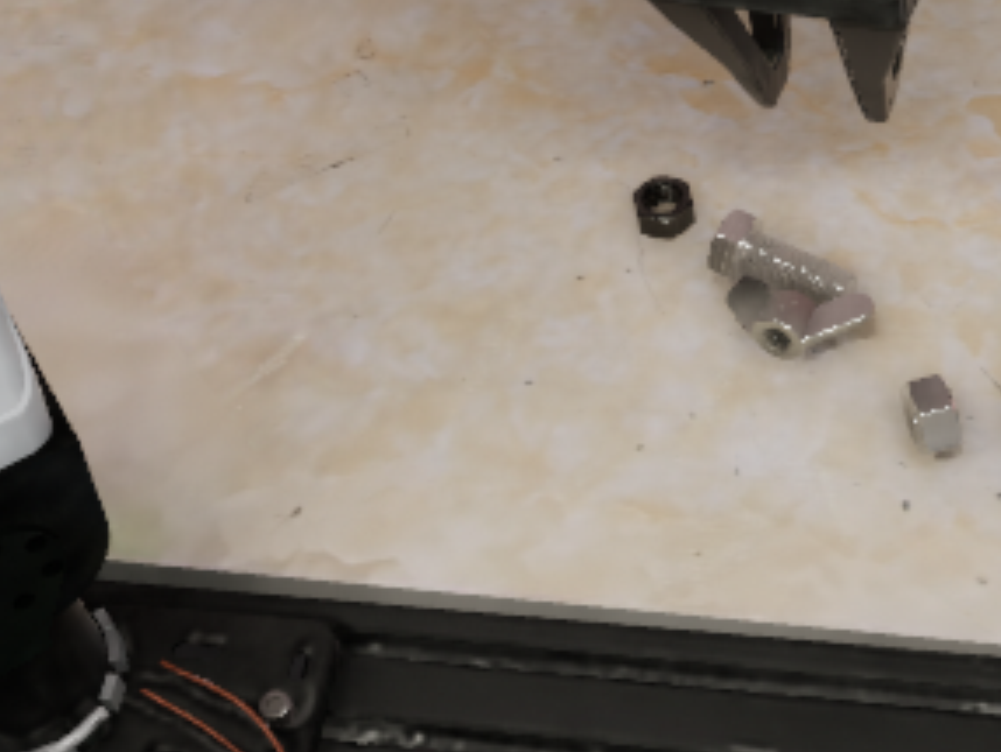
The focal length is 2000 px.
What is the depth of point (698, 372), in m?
0.686
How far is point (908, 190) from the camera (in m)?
0.716
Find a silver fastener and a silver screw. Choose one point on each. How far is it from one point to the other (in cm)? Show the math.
Silver fastener: pixel (785, 330), depth: about 66.8 cm
Silver screw: pixel (789, 267), depth: about 68.6 cm
Difference across the image: about 2.2 cm
Depth difference = 68.6 - 66.8 = 1.8 cm
Total distance = sqrt(difference across the image^2 + depth difference^2) = sqrt(2.2^2 + 1.8^2) = 2.8 cm
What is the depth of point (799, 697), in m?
0.606
